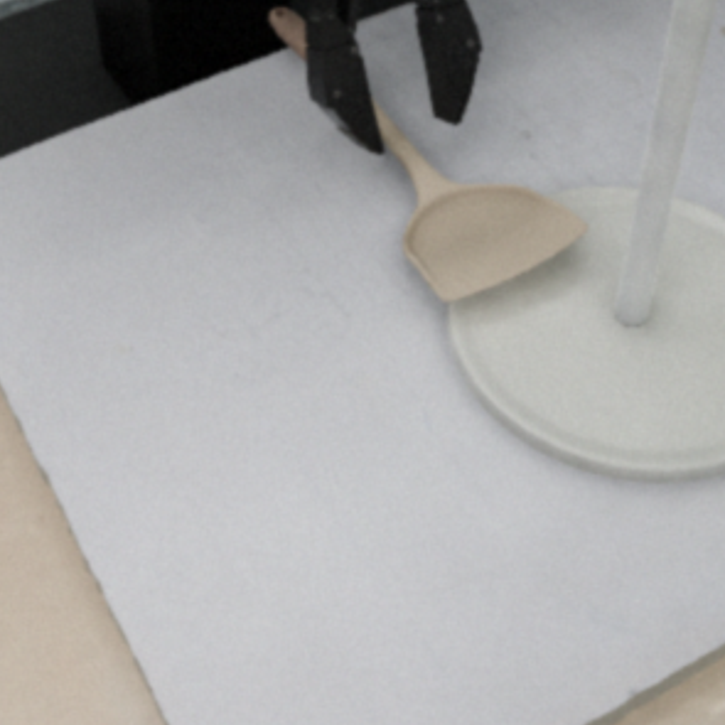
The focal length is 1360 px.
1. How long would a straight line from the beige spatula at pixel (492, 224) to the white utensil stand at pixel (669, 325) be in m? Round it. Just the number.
0.12
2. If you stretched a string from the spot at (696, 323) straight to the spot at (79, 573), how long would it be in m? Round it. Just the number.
0.37
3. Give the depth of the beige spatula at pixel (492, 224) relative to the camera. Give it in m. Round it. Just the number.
0.83
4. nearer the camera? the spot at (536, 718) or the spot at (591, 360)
spot at (536, 718)
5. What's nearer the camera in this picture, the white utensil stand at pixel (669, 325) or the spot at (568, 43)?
white utensil stand at pixel (669, 325)
